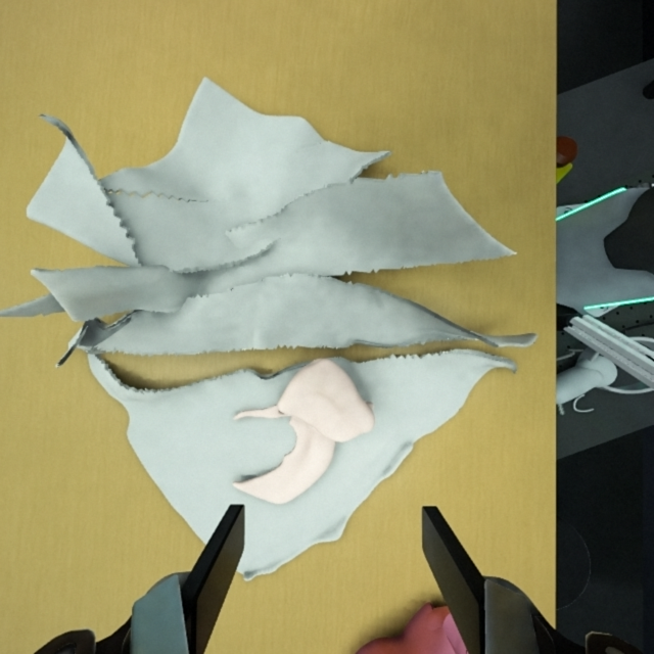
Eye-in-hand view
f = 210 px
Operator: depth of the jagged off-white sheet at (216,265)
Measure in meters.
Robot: 0.220 m
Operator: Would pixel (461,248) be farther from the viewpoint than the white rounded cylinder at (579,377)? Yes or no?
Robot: No
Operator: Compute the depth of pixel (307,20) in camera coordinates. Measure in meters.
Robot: 0.259 m
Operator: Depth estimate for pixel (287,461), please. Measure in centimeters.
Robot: 23.5 cm
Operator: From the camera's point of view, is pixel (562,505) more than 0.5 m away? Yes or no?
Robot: Yes
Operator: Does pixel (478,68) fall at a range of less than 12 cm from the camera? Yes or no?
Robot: No
